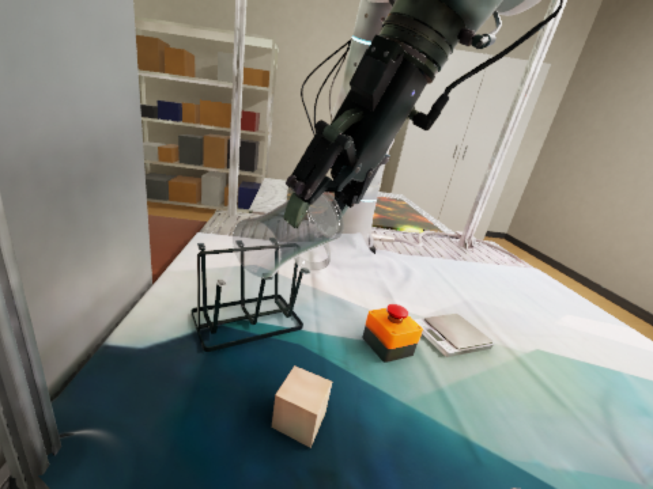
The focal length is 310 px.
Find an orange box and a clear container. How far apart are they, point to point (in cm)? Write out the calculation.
Orange box: pixel (382, 338), depth ≈ 55.8 cm
Clear container: pixel (263, 253), depth ≈ 38.6 cm
Difference across the image ≈ 25.6 cm
Depth difference = 55.8 − 38.6 = 17.2 cm
Total distance = √(difference across the image² + depth difference²) = √(25.6² + 17.2²) = 30.8 cm
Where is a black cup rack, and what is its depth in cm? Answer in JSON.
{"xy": [221, 284], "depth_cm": 46.8}
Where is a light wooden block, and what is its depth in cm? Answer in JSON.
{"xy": [308, 391], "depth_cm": 40.6}
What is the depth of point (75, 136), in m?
0.439
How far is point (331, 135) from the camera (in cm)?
28.9
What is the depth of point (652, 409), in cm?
53.8
